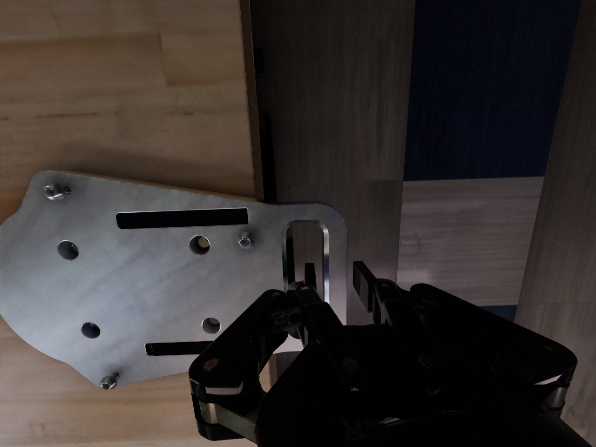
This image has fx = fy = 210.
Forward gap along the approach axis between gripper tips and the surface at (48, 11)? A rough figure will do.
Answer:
2 cm
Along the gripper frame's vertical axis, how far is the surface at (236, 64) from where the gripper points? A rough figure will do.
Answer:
15 cm up
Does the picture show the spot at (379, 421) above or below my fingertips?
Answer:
below
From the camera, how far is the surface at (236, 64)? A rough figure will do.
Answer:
15 cm
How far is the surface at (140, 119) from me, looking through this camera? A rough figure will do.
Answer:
16 cm
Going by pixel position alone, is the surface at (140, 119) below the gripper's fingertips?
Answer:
no
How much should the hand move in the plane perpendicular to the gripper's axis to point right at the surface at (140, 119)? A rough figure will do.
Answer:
15 cm to the left, 12 cm up
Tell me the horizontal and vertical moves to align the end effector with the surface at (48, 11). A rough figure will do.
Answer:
20 cm to the left, 19 cm up
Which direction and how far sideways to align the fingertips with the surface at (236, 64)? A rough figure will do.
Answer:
7 cm to the left
